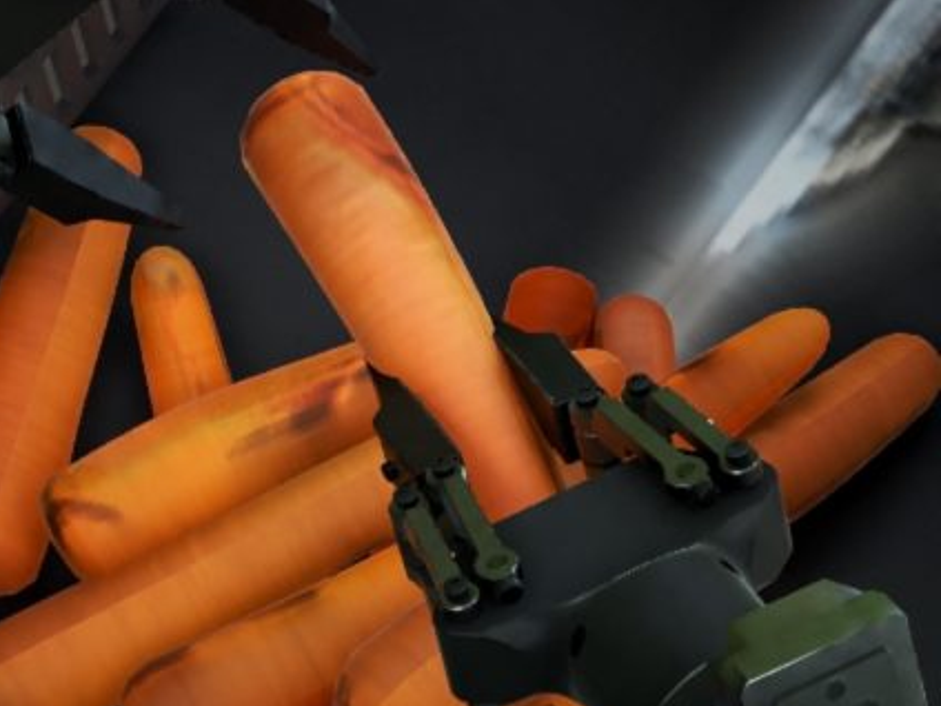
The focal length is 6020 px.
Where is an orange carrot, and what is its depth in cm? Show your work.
Location: (389, 216)
Edges: (350, 330), (461, 261)
Size in the image = √((461 - 350)² + (330 - 261)²) = 131 px
Physical size ≈ 3.3 cm
Depth = focal length · physical size / size in the image = 6020 · 3.3 / 131 = 151.6 cm
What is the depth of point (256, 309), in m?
1.817
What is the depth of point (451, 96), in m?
1.832
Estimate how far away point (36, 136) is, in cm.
152.0
